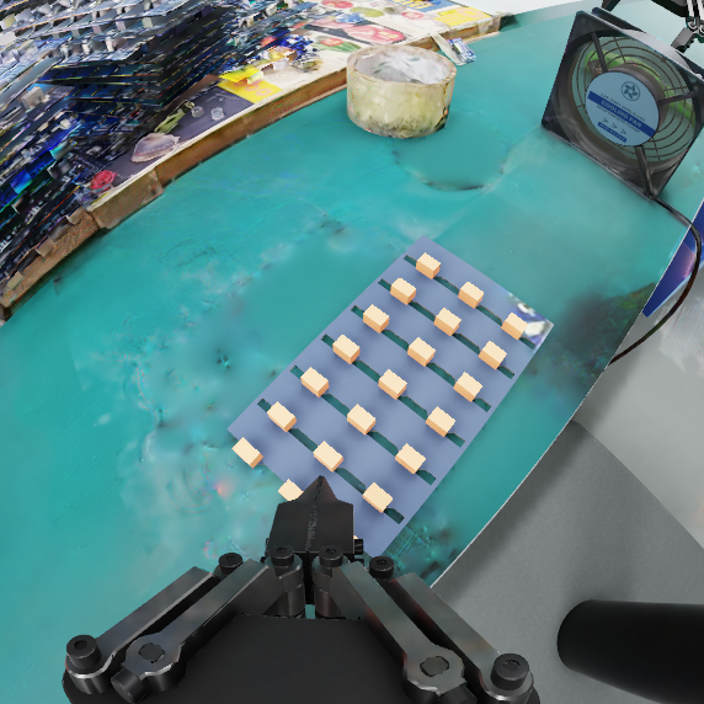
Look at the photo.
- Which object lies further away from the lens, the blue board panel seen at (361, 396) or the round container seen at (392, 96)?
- The round container
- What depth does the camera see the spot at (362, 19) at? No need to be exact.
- 40 cm
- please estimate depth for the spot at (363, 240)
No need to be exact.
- 27 cm
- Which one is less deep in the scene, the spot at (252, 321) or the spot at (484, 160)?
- The spot at (252, 321)
